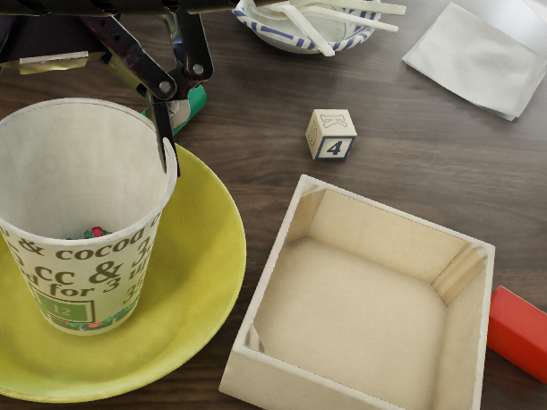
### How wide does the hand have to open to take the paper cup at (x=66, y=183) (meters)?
0.085 metres

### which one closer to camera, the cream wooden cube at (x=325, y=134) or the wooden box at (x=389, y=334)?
the wooden box

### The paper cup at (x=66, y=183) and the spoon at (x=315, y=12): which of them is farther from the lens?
the spoon

